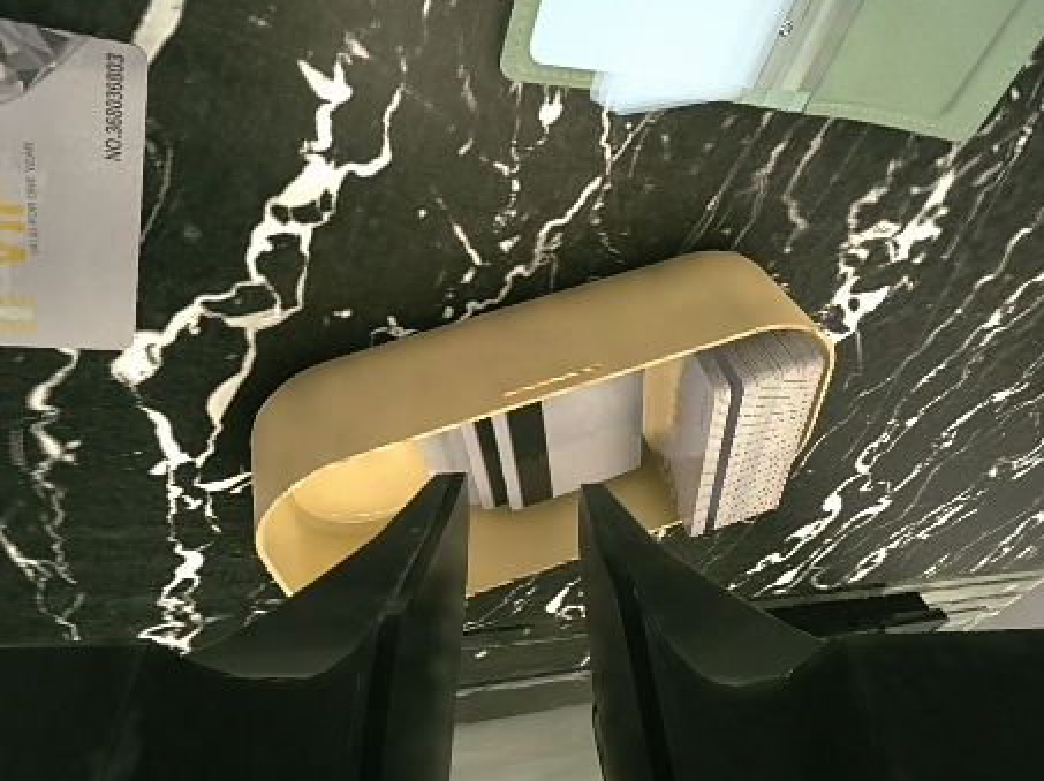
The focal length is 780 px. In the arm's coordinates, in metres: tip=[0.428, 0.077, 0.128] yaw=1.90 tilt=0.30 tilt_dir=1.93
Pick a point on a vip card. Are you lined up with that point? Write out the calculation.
Vip card: at (3, 215)
Where the gripper would land: (398, 175)
Offset right in the picture ≈ -0.091 m
Offset up in the picture ≈ 0.013 m (measured parallel to the ground, though from here the point appears below the landing spot)
Picture right, in the arm's axes = (cos(yaw), sin(yaw)) = (cos(1.90), sin(1.90)) = (-0.323, 0.946)
Picture up, in the arm's axes = (-sin(yaw), cos(yaw)) = (-0.946, -0.323)
Move = offset right · picture right + offset up · picture up = -0.091 · (-0.323, 0.946) + 0.013 · (-0.946, -0.323) = (0.017, -0.090) m
New position = tip + move = (0.428, 0.077) + (0.017, -0.090) = (0.445, -0.013) m
Length of the move = √(0.017² + (-0.090)²) = 0.092 m
Lined up (within 0.02 m)? 0.092 ≥ 0.02, so no
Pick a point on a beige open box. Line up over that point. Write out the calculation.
Beige open box: at (563, 342)
Where the gripper would land: (398, 175)
Offset right in the picture ≈ 0.035 m
Offset up in the picture ≈ -0.049 m
Picture right, in the arm's axes = (cos(yaw), sin(yaw)) = (cos(1.90), sin(1.90)) = (-0.323, 0.946)
Picture up, in the arm's axes = (-sin(yaw), cos(yaw)) = (-0.946, -0.323)
Move = offset right · picture right + offset up · picture up = 0.035 · (-0.323, 0.946) + (-0.049) · (-0.946, -0.323) = (0.035, 0.049) m
New position = tip + move = (0.428, 0.077) + (0.035, 0.049) = (0.463, 0.126) m
Length of the move = √(0.035² + 0.049²) = 0.060 m
Lined up before the move (within 0.02 m)? 0.060 ≥ 0.02, so no
